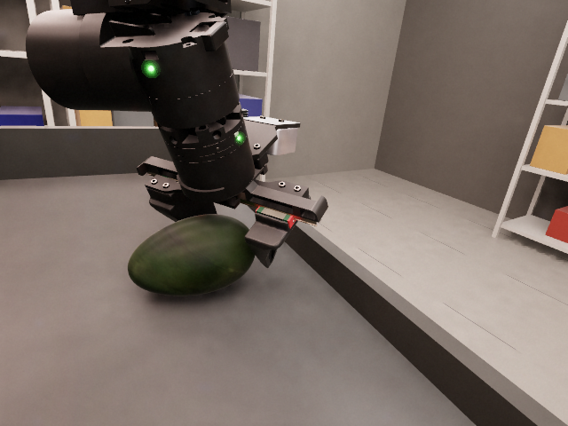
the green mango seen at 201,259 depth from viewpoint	25.7 centimetres
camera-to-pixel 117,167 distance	56.2 centimetres
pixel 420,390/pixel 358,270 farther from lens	Pixel 358,270
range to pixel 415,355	23.6 centimetres
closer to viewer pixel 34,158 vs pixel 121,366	Pixel 121,366
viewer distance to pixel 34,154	50.3 centimetres
